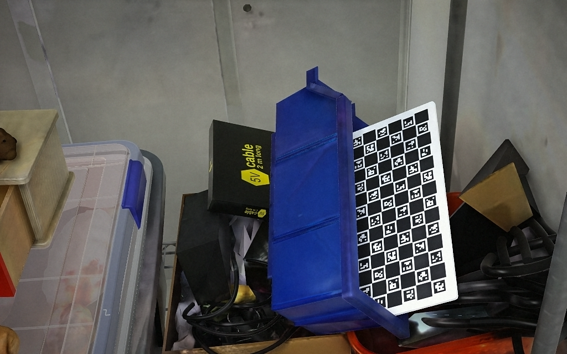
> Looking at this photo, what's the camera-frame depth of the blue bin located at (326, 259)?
879mm
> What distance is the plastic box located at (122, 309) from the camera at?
868mm
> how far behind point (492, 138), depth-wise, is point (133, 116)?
721mm
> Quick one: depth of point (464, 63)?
1323mm
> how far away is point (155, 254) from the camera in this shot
1002mm
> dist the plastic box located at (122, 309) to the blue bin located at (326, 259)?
245mm
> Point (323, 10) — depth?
1764mm
